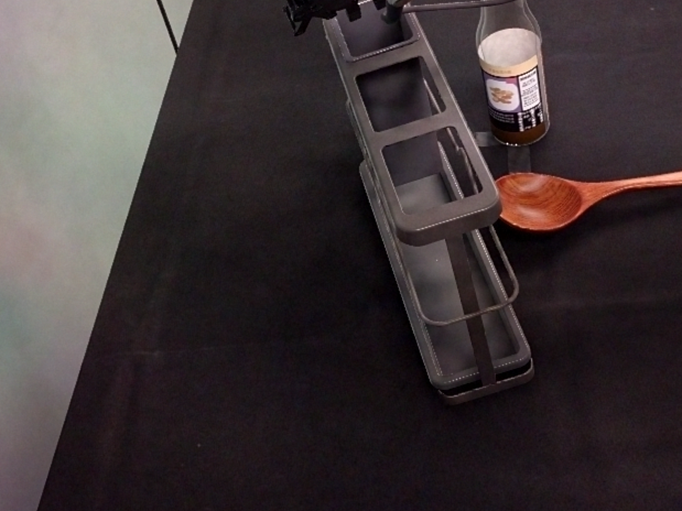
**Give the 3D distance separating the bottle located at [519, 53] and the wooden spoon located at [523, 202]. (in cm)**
Roughly 10.8 cm

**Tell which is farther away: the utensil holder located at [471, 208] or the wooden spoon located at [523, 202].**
The wooden spoon

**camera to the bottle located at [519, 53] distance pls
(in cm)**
Roughly 75.7 cm

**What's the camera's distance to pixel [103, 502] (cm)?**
Roughly 68.8 cm

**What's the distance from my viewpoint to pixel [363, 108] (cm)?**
Roughly 64.4 cm

